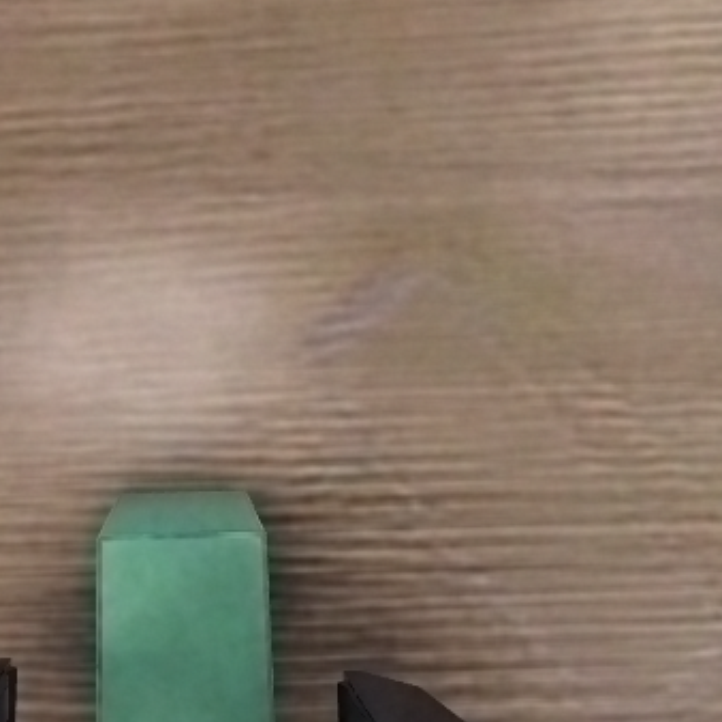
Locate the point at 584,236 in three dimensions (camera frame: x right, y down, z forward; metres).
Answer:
(0.046, -0.032, 0.145)

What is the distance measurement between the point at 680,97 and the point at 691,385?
0.07 m

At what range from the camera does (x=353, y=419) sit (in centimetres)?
12.7

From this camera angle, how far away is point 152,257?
111mm

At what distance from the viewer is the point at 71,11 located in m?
0.10

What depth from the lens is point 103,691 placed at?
0.08 meters

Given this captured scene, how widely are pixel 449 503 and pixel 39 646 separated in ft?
0.31

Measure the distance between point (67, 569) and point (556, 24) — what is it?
17.3cm

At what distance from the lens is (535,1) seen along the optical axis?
141mm

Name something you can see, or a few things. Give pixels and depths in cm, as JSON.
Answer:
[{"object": "green block", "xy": [161, 673], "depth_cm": 8.7}]

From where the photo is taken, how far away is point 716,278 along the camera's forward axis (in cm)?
15.5

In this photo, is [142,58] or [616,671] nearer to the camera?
[142,58]

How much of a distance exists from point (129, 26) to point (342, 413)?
10.6 cm

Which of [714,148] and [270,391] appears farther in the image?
[714,148]

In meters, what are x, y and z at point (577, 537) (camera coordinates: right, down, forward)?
(0.040, 0.035, 0.144)

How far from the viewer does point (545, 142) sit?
0.14 m

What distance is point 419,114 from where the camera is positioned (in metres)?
0.13
